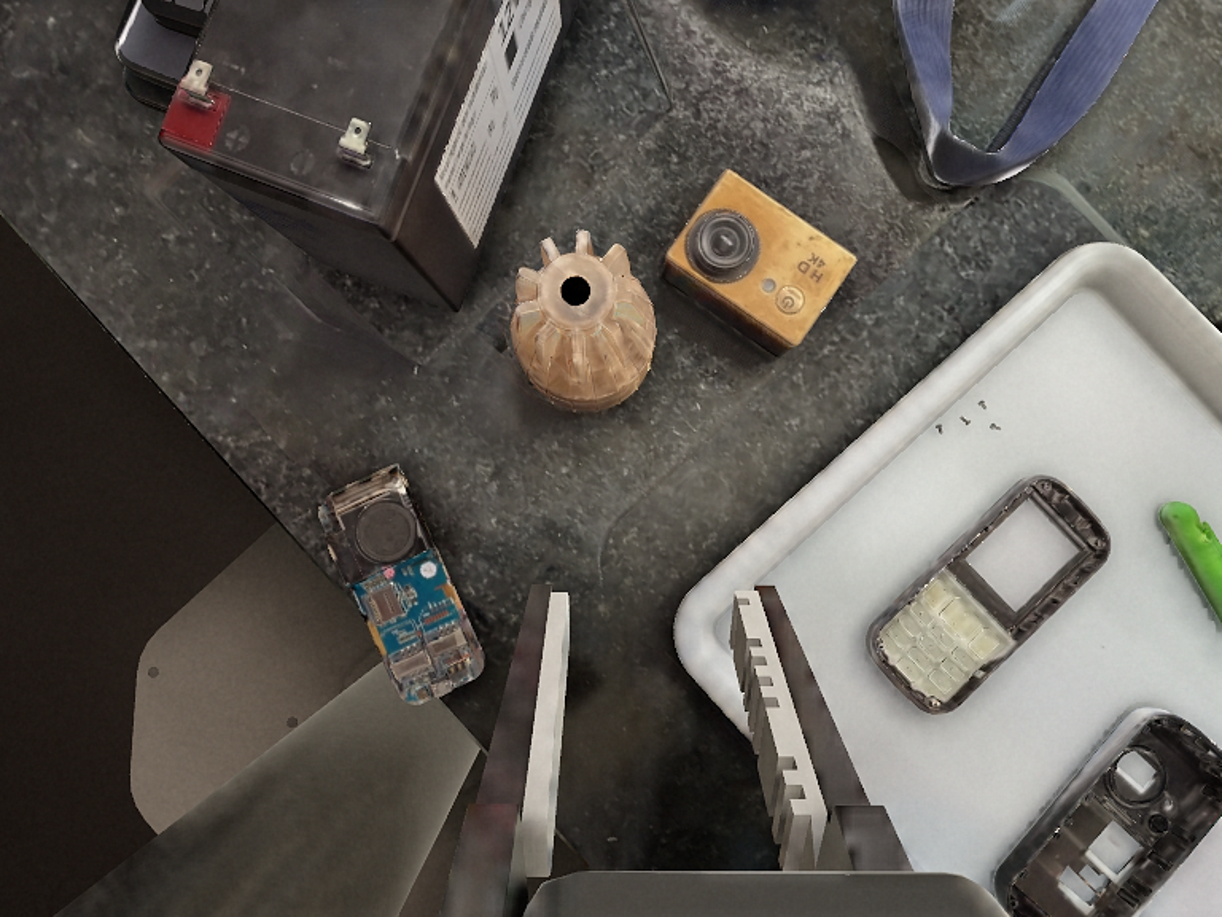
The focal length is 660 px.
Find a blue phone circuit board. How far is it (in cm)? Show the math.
Pixel: (441, 640)
Endpoints: (353, 482), (447, 692)
Apparent size = sqrt((447 - 353)**2 + (692 - 482)**2) = 230 px
Actual size ~ 9.1 cm
Distance from the camera = focal length * actual size / apparent size = 660 * 9.1 / 230 = 26.1 cm
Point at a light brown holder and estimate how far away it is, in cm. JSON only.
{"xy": [565, 343], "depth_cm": 20.4}
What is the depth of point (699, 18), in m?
0.28
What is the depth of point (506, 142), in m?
0.25
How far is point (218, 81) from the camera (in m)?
0.17
